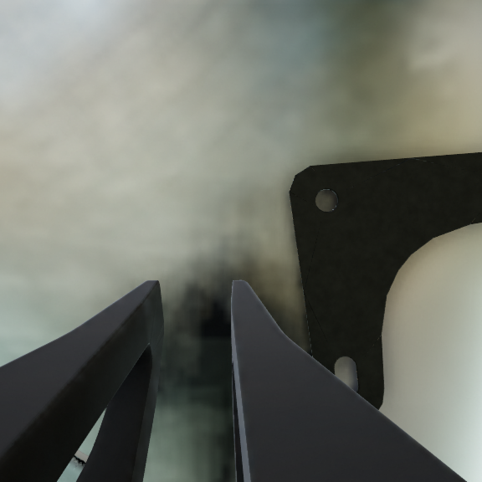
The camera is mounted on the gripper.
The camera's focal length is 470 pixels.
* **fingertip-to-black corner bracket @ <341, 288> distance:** 47 millimeters
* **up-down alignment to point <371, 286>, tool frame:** 13 millimeters down
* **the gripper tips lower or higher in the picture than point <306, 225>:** lower
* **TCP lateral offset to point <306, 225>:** 28 millimeters to the right
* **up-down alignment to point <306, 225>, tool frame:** 2 millimeters up
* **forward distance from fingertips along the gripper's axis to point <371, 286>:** 24 millimeters
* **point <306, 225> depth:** 134 millimeters
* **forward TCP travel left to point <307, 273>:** 26 millimeters
